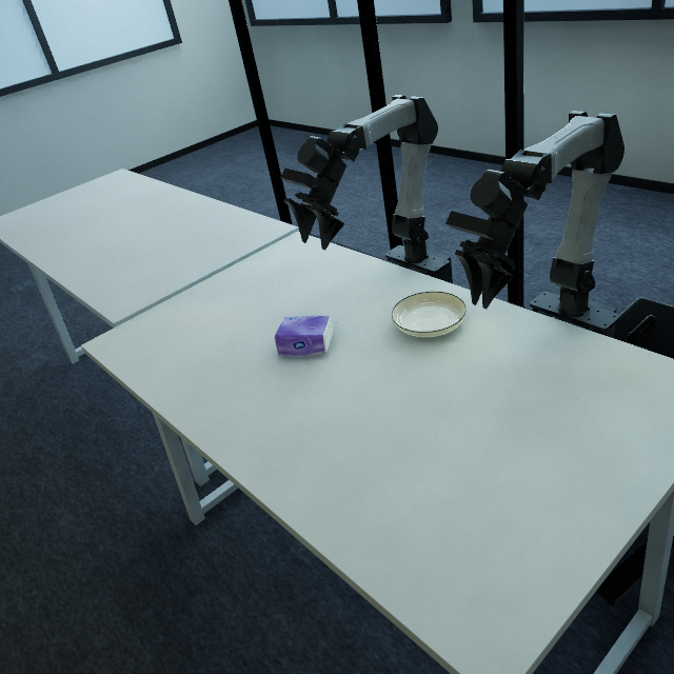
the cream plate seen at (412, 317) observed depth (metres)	1.56
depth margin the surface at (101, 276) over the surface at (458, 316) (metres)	0.54
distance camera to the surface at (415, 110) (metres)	1.56
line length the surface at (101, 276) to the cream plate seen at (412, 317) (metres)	1.11
